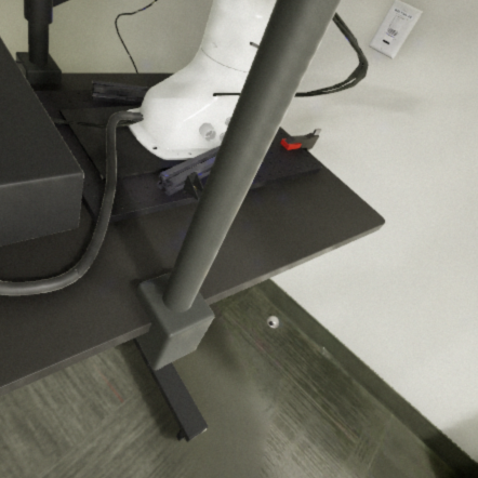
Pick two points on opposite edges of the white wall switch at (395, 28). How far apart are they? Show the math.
True span ≈ 7.3 cm
Edges: (383, 21), (407, 35)
Span in the image = √((407 - 383)² + (35 - 21)²) = 28 px
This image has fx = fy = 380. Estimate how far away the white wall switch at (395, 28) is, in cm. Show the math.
Distance = focal length · true span / span in the image = 380 · 7.3 / 28 = 99.1 cm
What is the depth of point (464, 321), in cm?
112.7
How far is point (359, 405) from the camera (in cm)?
140.3
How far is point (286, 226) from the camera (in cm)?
58.7
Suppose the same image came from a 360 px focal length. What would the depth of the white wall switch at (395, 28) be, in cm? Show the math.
Distance = focal length · true span / span in the image = 360 · 7.3 / 28 = 93.9 cm
